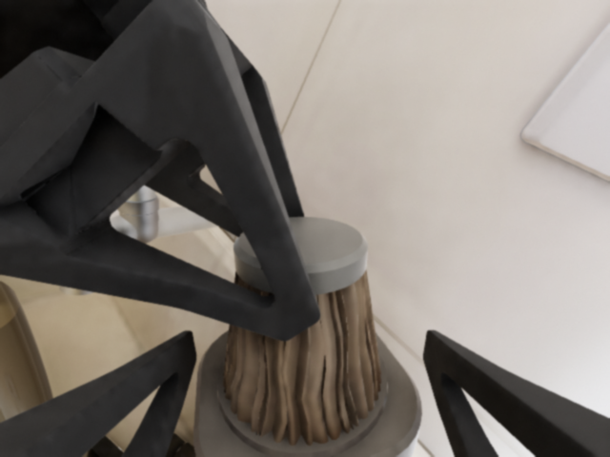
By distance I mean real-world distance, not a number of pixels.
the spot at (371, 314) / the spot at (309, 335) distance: 30 millimeters
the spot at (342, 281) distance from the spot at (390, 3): 227 millimeters
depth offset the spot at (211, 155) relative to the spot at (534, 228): -121 millimeters
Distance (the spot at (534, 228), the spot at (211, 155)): 199 millimeters
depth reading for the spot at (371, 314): 107 millimeters
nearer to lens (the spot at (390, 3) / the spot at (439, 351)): the spot at (439, 351)
